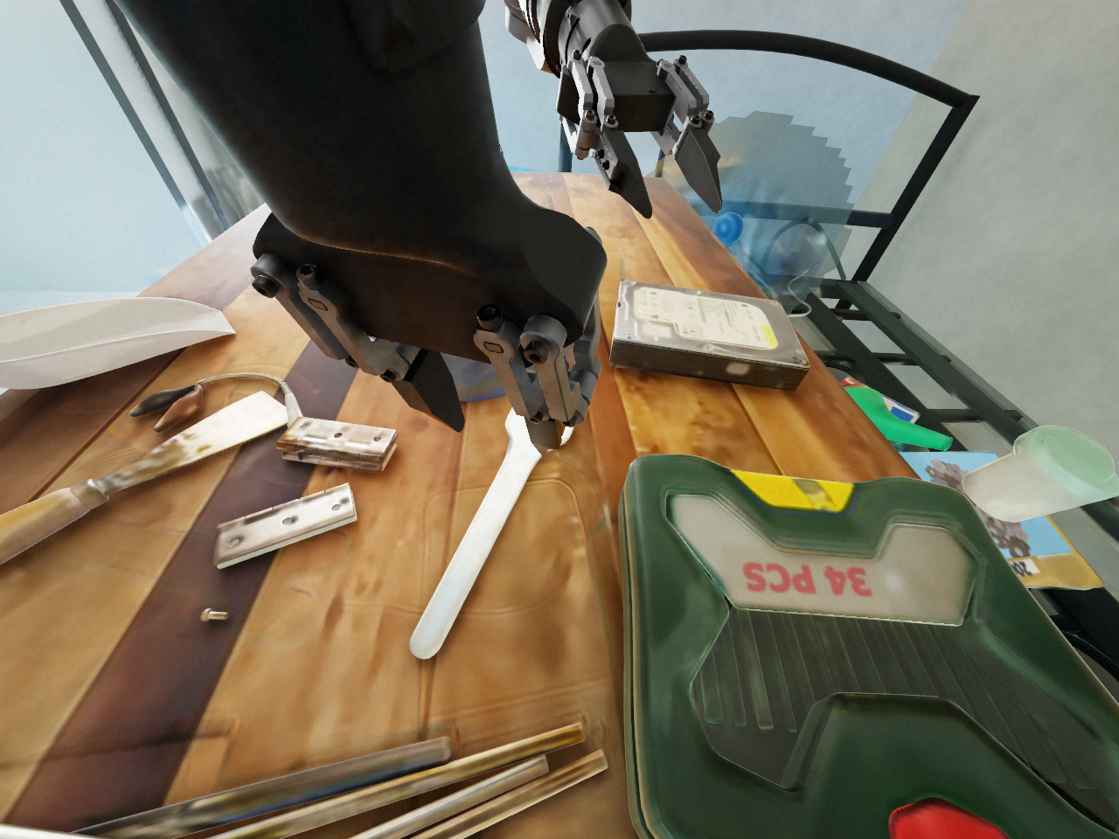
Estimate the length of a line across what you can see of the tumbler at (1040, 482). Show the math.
Real span: about 11.6 cm
Edge pixels: (1027, 431), (1048, 513)
Span in the image = sqrt((1048 - 1027)^2 + (513 - 431)^2) = 85 px
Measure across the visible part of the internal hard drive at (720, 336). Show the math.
Real span: about 14.9 cm
Edge pixels: (614, 322), (802, 348)
Span in the image = sqrt((802 - 614)^2 + (348 - 322)^2) = 190 px
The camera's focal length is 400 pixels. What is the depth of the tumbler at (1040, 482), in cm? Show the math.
Distance from the camera = focal length * real span / span in the image = 400 * 11.6 / 85 = 54.6 cm
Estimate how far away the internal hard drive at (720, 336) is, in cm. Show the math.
Distance from the camera = focal length * real span / span in the image = 400 * 14.9 / 190 = 31.4 cm
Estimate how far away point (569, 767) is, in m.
0.148
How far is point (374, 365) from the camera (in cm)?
13.7
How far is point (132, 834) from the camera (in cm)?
12.8
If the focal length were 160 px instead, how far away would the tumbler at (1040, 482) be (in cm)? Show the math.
Distance from the camera = focal length * real span / span in the image = 160 * 11.6 / 85 = 21.8 cm
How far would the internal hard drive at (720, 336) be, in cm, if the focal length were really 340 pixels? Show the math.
Distance from the camera = focal length * real span / span in the image = 340 * 14.9 / 190 = 26.7 cm
